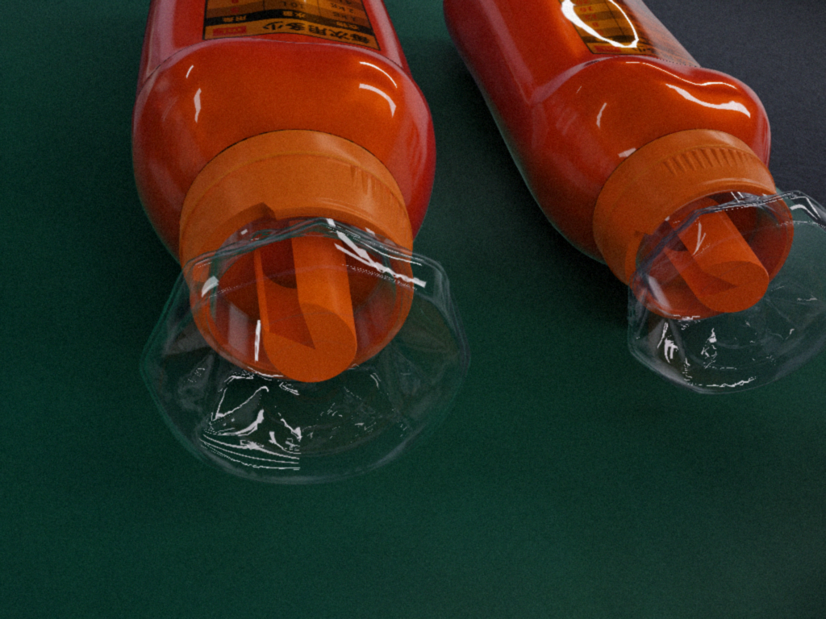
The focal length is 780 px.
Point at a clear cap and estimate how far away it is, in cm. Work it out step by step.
Pixel: (334, 349)
Endpoints: (171, 291), (443, 420)
Size in pixels = √((443 − 171)² + (420 − 291)²) = 301 px
Physical size ≈ 6.2 cm
Distance from the camera = focal length × physical size / size in pixels = 780 × 6.2 / 301 = 16.1 cm
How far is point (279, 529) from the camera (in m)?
0.167
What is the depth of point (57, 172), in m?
0.256
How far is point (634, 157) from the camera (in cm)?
23.8
